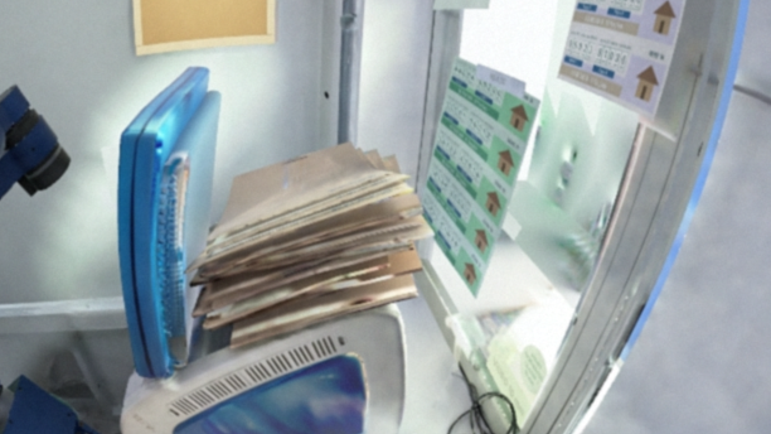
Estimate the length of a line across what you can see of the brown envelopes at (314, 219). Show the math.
True size ≈ 22.9 cm
Endpoints: (190, 263), (410, 187)
Size in pixels = sqrt((410 - 190)^2 + (263 - 187)^2) = 233 px
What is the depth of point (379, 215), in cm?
44.4
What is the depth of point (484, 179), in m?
0.645
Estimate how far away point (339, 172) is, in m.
0.614
